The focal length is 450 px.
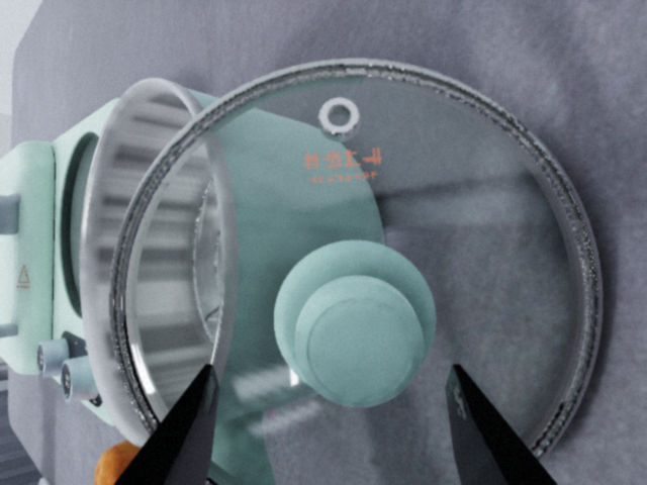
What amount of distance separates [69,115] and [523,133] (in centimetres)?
66.5

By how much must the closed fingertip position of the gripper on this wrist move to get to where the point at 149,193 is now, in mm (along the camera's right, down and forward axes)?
(-58, -50, 34)

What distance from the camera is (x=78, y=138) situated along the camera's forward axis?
0.40 metres

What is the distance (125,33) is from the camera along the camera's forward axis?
48.0 cm

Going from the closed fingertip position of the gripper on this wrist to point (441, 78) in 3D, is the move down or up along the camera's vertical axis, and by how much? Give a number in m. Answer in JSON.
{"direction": "up", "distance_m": 0.085}

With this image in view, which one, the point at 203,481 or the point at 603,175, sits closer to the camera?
the point at 203,481

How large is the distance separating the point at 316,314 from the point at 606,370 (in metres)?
0.11

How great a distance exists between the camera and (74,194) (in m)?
0.44

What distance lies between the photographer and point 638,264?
14.4 centimetres

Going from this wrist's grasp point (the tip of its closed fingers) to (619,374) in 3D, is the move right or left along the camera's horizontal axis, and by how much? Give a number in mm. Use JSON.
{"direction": "right", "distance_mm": 93}

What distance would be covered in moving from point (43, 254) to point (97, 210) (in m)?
0.24

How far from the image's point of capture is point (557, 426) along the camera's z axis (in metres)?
0.15

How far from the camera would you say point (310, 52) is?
261mm

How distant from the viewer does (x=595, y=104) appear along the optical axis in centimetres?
15.3

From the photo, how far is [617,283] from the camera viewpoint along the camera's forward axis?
0.485 ft

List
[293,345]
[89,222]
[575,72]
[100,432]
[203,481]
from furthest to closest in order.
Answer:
1. [100,432]
2. [89,222]
3. [575,72]
4. [293,345]
5. [203,481]

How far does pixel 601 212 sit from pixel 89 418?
590 millimetres

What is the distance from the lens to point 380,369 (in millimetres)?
108

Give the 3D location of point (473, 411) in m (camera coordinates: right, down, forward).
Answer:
(0.032, 0.036, 0.096)

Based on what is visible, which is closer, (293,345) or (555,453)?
(293,345)

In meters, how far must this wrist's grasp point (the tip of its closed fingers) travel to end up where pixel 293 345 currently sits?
0.03

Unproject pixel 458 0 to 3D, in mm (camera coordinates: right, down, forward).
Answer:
(57, -102, 192)

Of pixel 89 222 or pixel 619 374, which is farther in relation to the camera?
pixel 89 222

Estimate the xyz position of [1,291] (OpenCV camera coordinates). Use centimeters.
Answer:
(-35.0, 5.3, 49.4)

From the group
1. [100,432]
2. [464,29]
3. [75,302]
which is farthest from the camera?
[100,432]

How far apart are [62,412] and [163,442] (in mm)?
675

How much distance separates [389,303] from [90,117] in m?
0.36
